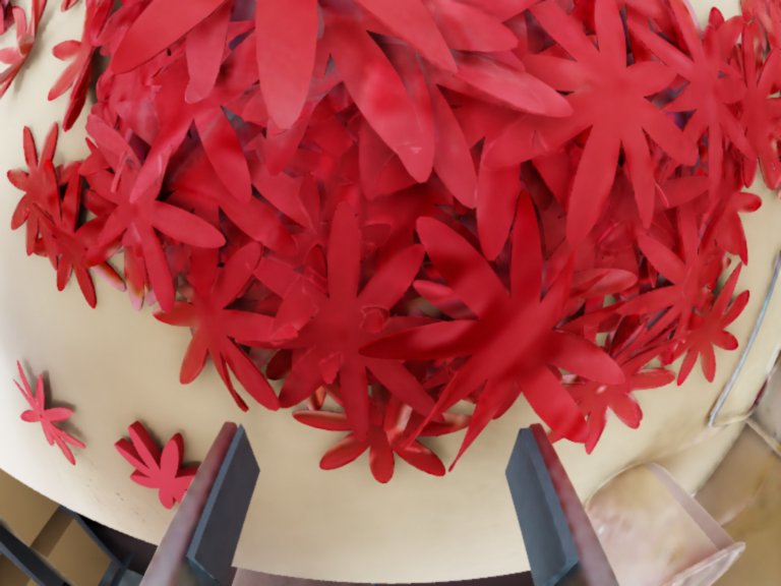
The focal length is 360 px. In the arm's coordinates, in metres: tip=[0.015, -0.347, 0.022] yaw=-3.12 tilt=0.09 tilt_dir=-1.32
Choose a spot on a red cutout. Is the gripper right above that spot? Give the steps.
Red cutout: pixel (175, 226)
Going straight down, the gripper lands at: (384, 411)
Gap right in the image ≈ -0.055 m
Gap up in the image ≈ 0.066 m
Image right, in the arm's axes = (cos(yaw), sin(yaw)) = (cos(-3.12), sin(-3.12)) = (-1.000, -0.022)
Image up, in the arm's axes = (-sin(yaw), cos(yaw)) = (0.022, -1.000)
Move = gap right * image right + gap up * image up = -0.055 * (-1.000, -0.022) + 0.066 * (0.022, -1.000) = (0.056, -0.065) m
New position = tip + move = (0.015, -0.347) + (0.056, -0.065) = (0.071, -0.412) m
Distance to move = sqrt(0.056^2 + (-0.065)^2) = 0.086 m
Lined up (within 0.02 m)? 0.086 >= 0.02, so no
